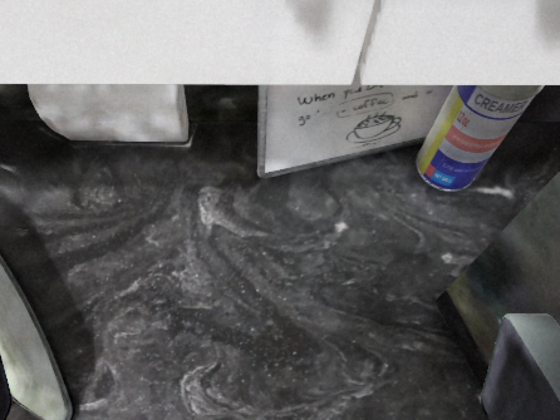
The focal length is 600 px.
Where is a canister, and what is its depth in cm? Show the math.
Location: (479, 113)
Edges: (440, 110), (495, 150)
Span in the image = sqrt((495 - 440)**2 + (150 - 110)**2) = 68 px
Actual span ~ 7.5 cm
Depth = focal length * actual span / span in the image = 600 * 7.5 / 68 = 66.2 cm
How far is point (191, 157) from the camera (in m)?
0.756
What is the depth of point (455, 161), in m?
0.680
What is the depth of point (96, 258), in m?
0.698
